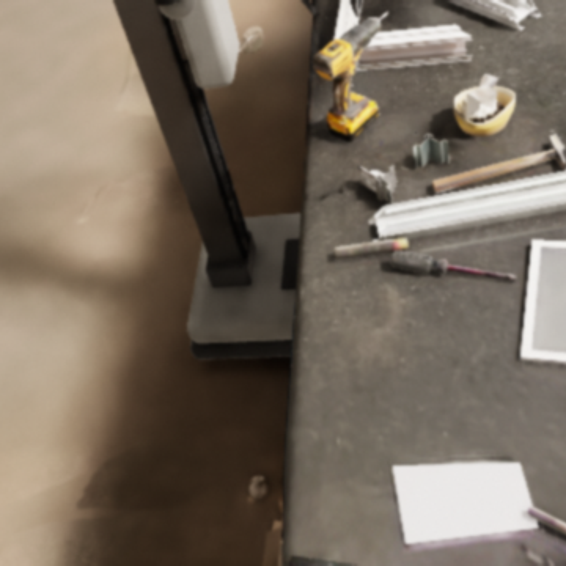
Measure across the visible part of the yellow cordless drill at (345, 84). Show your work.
Real size ≈ 23.5 cm
Edge pixels: (341, 139), (351, 28)
Size in pixels = √((351 − 341)² + (139 − 28)²) = 111 px
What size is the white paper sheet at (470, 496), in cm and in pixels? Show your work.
Real size ≈ 18.8 cm
Edge pixels: (399, 505), (528, 489)
Size in pixels = √((528 − 399)² + (505 − 489)²) = 130 px
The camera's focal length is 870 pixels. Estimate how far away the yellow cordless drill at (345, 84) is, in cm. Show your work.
Depth = focal length × real size / size in pixels = 870 × 23.5 / 111 = 184.2 cm
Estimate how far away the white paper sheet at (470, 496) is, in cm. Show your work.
Depth = focal length × real size / size in pixels = 870 × 18.8 / 130 = 125.8 cm
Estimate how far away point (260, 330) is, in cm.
252.8
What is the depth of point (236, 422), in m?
2.551
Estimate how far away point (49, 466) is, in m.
2.624
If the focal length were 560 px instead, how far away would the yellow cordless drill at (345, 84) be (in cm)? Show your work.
Depth = focal length × real size / size in pixels = 560 × 23.5 / 111 = 118.6 cm
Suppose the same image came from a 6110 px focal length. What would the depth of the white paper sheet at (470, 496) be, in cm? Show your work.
Depth = focal length × real size / size in pixels = 6110 × 18.8 / 130 = 883.6 cm
